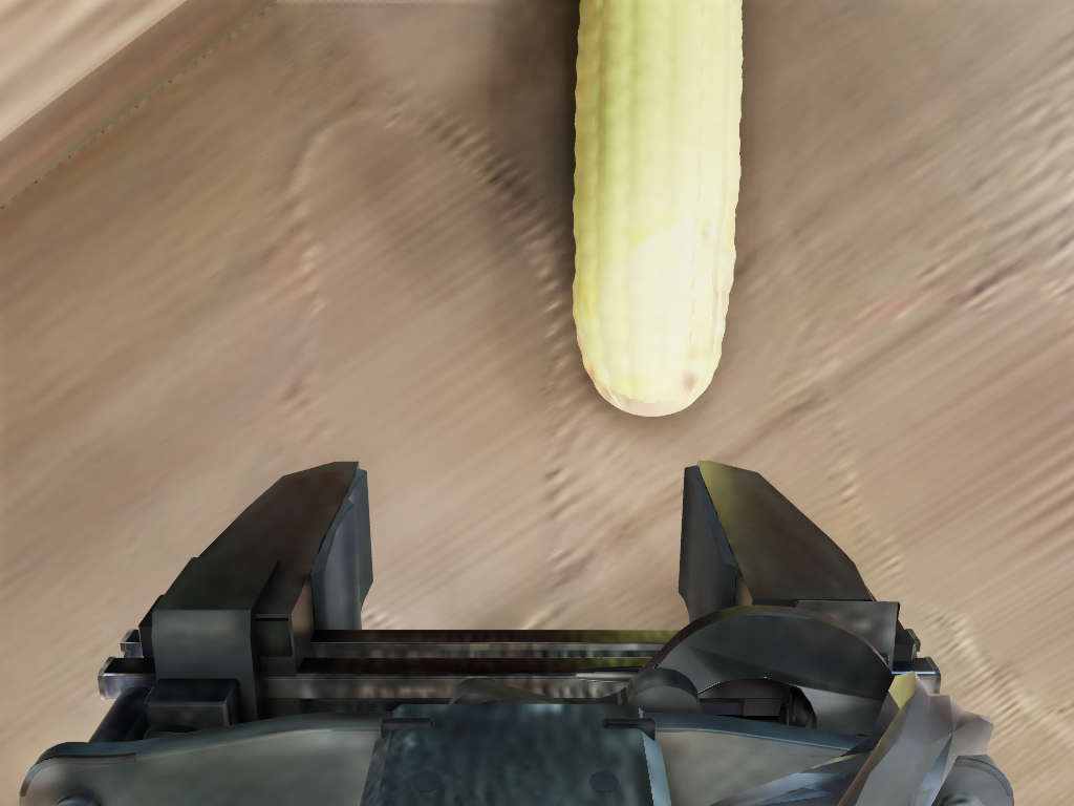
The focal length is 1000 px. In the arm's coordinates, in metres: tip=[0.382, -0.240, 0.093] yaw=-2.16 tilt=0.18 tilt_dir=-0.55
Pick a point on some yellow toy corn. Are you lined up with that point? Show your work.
Yellow toy corn: pixel (682, 77)
Going straight down, the gripper lands at: (531, 445)
Offset right in the picture ~ 0.028 m
Offset up in the picture ~ 0.077 m
Picture right, in the arm's axes = (cos(yaw), sin(yaw)) = (cos(-2.16), sin(-2.16)) = (-0.556, -0.831)
Picture up, in the arm's axes = (-sin(yaw), cos(yaw)) = (0.831, -0.556)
Move = offset right * picture right + offset up * picture up = 0.028 * (-0.556, -0.831) + 0.077 * (0.831, -0.556) = (0.048, -0.066) m
Goal = tip + move = (0.382, -0.240) + (0.048, -0.066) = (0.430, -0.306) m
Length of the move = sqrt(0.048**2 + (-0.066)**2) = 0.082 m
Lined up (within 0.02 m)? 0.082 >= 0.02, so no
